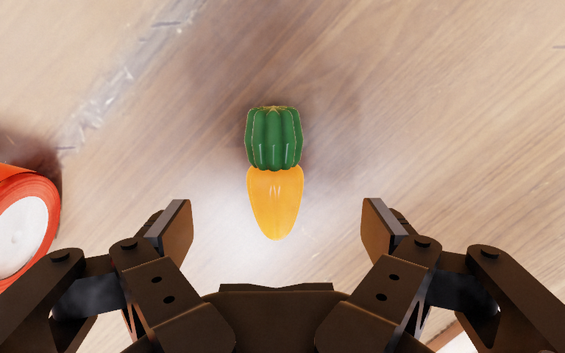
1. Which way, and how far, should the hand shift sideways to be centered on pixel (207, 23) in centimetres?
4.4 to the left
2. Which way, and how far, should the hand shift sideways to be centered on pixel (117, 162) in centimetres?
11.7 to the left
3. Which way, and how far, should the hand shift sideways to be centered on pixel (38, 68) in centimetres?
15.9 to the left
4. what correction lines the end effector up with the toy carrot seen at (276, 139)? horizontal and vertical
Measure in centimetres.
0.0 to the left; 2.6 up
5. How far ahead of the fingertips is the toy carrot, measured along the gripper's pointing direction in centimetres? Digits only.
4.7
